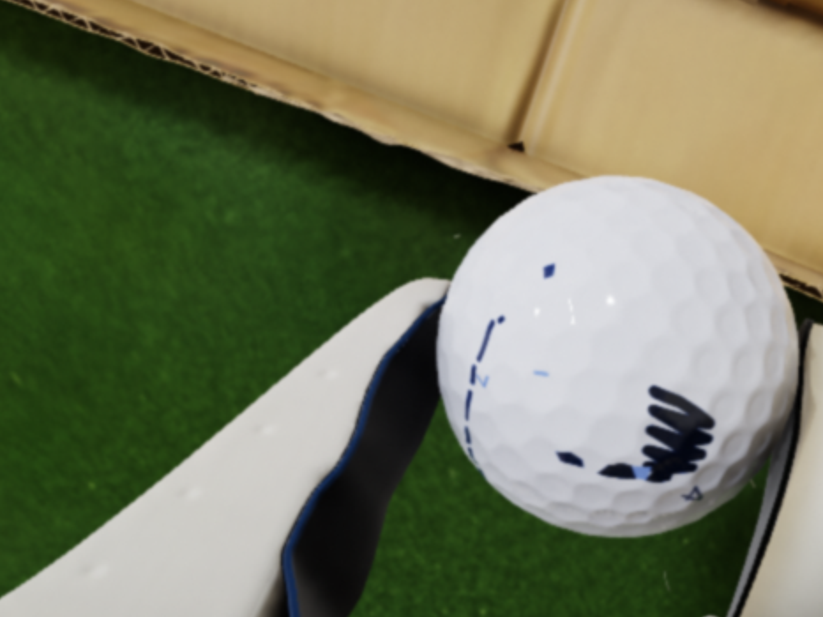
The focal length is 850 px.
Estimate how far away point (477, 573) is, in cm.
21.0
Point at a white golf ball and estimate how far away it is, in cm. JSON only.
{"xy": [569, 398], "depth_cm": 8.4}
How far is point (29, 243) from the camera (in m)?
0.206
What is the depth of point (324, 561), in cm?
7.6
